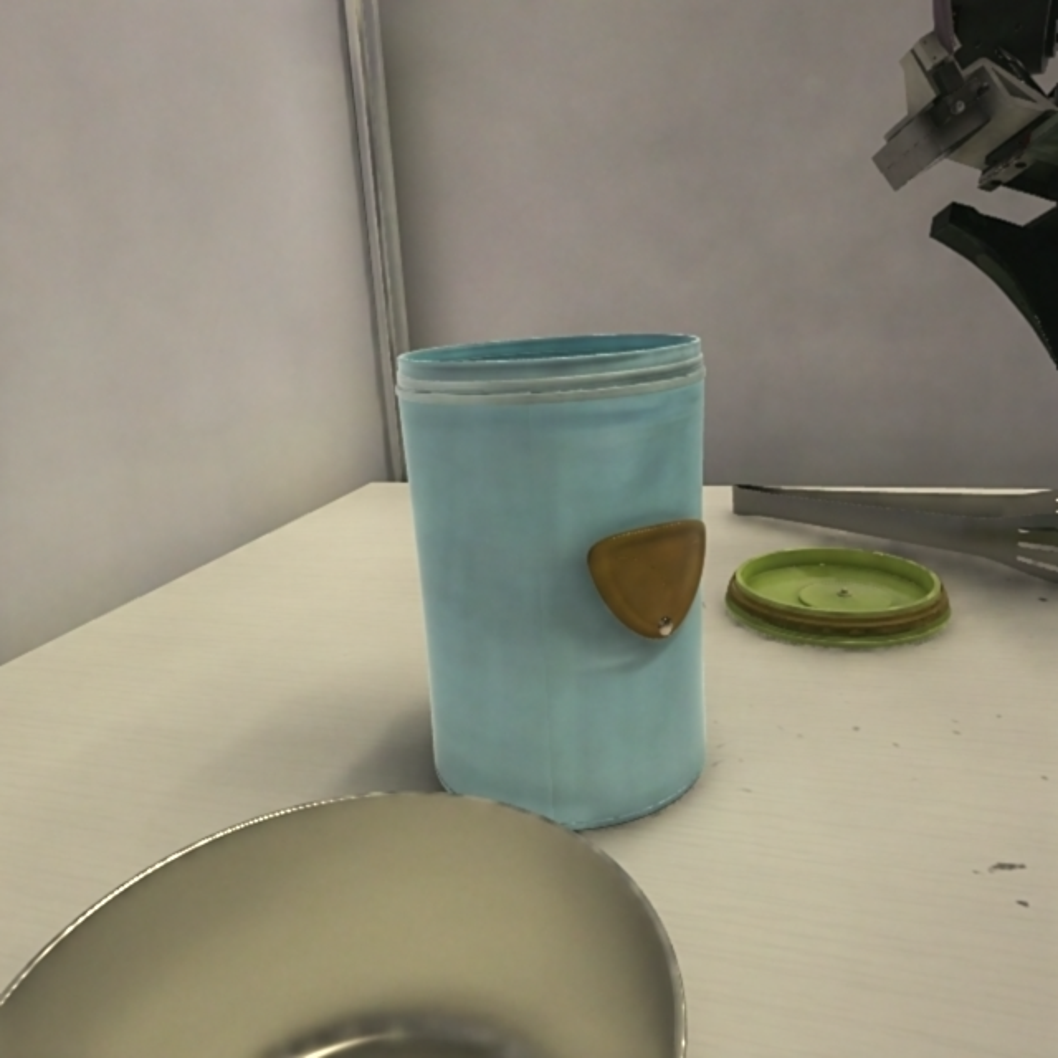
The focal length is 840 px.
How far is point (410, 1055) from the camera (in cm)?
19.6
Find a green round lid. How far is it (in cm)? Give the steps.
Position in the image: (875, 589)
Opposite edges: (724, 597), (948, 597)
Size in the image = 948 - 724 = 224 px
Real size ≈ 11.0 cm
Distance = focal length * real size / size in the image = 840 * 11.0 / 224 = 41.2 cm
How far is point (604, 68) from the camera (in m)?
0.750
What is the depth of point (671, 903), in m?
0.249
